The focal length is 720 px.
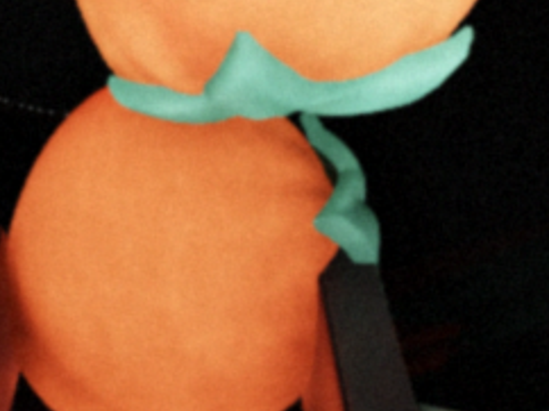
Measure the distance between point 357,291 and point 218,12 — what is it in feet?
0.114

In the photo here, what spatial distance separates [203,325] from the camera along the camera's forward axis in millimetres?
76

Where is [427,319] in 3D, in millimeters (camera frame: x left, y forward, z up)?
(-23, 113, -18)

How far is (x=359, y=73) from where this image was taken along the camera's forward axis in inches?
2.79

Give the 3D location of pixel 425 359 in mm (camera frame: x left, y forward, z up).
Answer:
(-23, 111, -23)

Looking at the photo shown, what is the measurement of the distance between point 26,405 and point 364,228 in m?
0.062

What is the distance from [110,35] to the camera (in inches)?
2.77

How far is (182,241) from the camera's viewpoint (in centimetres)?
7.5

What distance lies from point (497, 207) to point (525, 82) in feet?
0.059

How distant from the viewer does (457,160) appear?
0.380 ft

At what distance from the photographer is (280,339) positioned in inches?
3.14

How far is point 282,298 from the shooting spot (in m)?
0.079

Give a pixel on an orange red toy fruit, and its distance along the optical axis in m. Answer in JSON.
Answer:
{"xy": [128, 284], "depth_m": 0.075}

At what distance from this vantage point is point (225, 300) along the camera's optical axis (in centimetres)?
7.6
